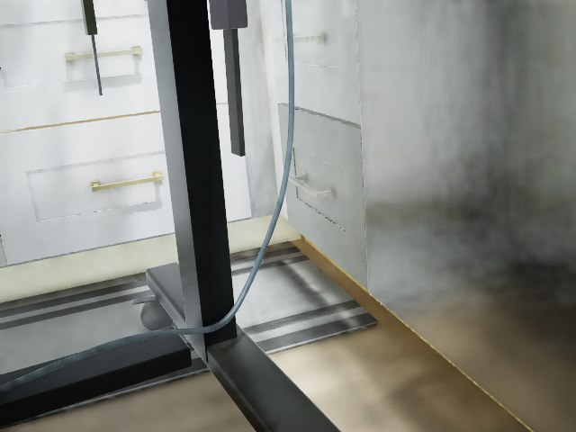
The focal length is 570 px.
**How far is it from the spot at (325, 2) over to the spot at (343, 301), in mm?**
distance from the spot at (325, 2) to the spot at (343, 301) is roughly 582 millimetres

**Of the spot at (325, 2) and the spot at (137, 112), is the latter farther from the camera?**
Yes

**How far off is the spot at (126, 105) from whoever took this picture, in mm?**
The camera depth at the spot at (126, 105) is 1186 millimetres.

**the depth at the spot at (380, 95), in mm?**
Looking through the camera, the spot at (380, 95) is about 778 millimetres away.

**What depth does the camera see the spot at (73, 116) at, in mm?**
Looking through the camera, the spot at (73, 116) is about 1156 millimetres away.

